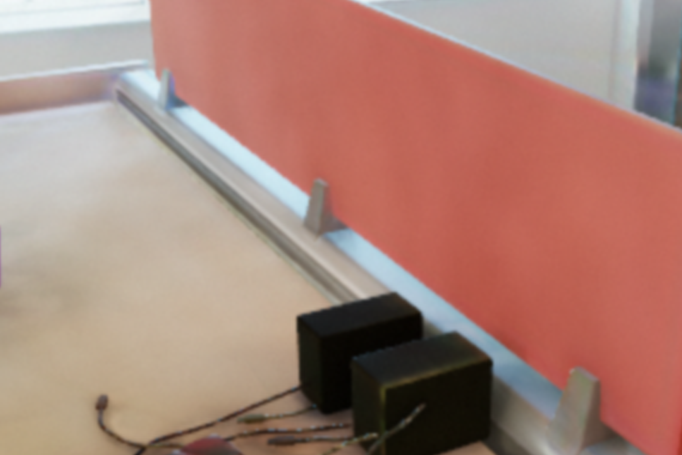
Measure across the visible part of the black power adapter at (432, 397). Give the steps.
Real size ≈ 15.0 cm
Edges: (351, 419), (492, 381)
Apparent size = √((492 − 351)² + (419 − 381)²) = 146 px
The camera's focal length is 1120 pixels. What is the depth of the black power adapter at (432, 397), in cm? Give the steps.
Distance from the camera = focal length × real size / apparent size = 1120 × 15.0 / 146 = 115.1 cm
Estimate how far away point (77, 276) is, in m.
1.54
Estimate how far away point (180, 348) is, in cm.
136.1
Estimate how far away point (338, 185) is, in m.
1.51
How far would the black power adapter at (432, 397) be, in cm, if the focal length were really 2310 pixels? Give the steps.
Distance from the camera = focal length × real size / apparent size = 2310 × 15.0 / 146 = 237.3 cm
